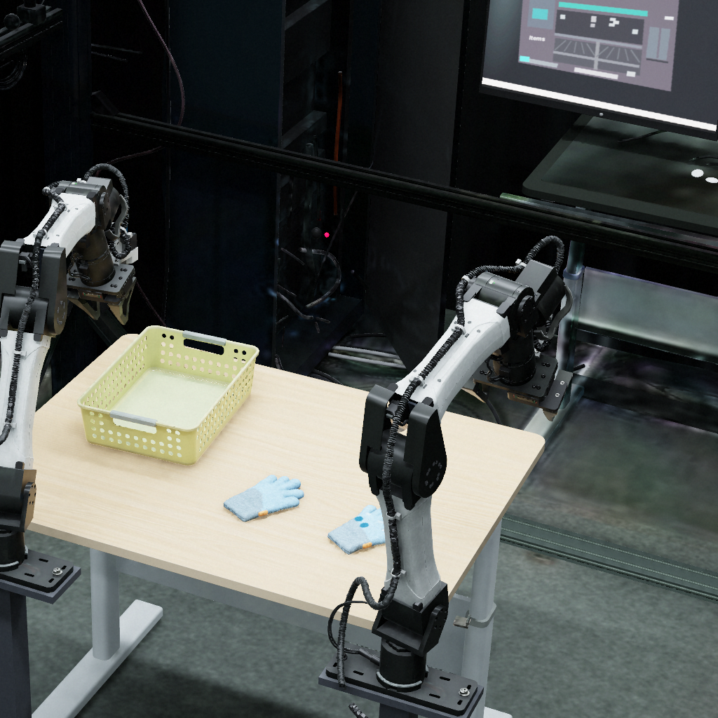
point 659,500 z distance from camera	411 centimetres
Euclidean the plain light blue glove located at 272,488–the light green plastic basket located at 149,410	32 centimetres
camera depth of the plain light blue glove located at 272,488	293 centimetres
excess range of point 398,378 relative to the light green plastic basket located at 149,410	139 centimetres
